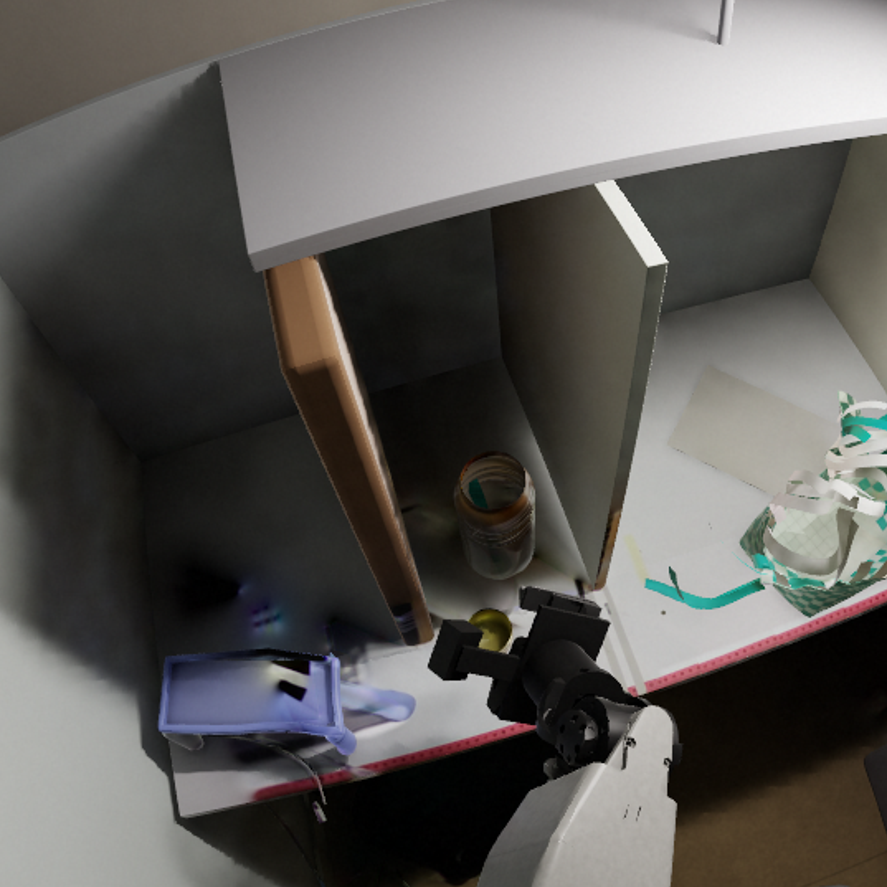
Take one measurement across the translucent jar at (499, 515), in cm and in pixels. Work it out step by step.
Real size ≈ 8.3 cm
Edge pixels: (457, 515), (535, 515)
Size in the image = 535 - 457 = 78 px
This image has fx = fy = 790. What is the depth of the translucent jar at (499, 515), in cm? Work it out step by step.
Distance = focal length · real size / size in the image = 790 · 8.3 / 78 = 84.1 cm
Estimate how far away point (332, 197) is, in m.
0.491
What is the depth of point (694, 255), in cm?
98.2
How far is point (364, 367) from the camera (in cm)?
103.3
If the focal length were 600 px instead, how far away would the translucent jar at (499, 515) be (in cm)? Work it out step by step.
Distance = focal length · real size / size in the image = 600 · 8.3 / 78 = 63.8 cm
